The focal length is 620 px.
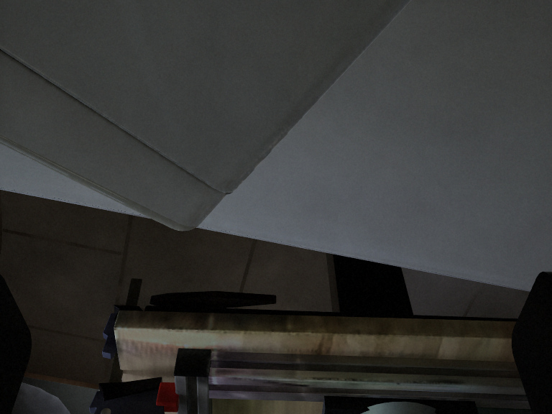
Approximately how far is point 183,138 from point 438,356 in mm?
581

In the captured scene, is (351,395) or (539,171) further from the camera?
(351,395)

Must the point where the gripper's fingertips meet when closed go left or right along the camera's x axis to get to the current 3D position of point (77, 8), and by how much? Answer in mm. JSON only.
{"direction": "left", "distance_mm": 59}

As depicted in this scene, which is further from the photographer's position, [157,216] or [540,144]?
[540,144]

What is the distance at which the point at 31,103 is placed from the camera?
0.665 feet

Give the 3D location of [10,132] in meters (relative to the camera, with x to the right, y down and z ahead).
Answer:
(-0.090, -0.025, 0.209)

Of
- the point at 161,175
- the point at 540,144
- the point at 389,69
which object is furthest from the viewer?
the point at 540,144

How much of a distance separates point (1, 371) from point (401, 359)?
65.6 centimetres

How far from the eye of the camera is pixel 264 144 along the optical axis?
0.212 metres

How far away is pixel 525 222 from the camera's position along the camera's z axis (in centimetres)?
60.5

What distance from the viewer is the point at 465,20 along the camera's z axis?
495mm

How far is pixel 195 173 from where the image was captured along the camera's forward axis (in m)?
0.218

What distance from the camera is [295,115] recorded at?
0.206 metres

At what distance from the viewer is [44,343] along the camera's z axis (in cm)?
176.7

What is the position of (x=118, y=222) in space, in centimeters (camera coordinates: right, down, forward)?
(-38.9, 3.8, 152.8)

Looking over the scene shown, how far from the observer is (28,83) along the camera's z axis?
19.9 centimetres

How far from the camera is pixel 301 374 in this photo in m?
0.682

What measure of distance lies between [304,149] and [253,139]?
354 mm

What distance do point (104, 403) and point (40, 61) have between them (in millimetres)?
563

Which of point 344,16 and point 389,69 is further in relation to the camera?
point 389,69

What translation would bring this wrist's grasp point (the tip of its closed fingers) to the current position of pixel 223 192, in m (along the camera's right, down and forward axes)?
(-0.019, -0.012, 0.112)

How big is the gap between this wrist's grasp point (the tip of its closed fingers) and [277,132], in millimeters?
102

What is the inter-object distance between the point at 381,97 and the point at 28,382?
1.542 metres

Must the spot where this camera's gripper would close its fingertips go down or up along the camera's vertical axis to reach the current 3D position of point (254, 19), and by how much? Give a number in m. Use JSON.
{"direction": "up", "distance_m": 0.063}

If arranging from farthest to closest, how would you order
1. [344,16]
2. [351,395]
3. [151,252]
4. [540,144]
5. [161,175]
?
[151,252] > [351,395] > [540,144] > [161,175] > [344,16]

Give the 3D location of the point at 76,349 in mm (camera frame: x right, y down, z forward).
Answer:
(-575, 412, 1780)

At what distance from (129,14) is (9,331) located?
116mm
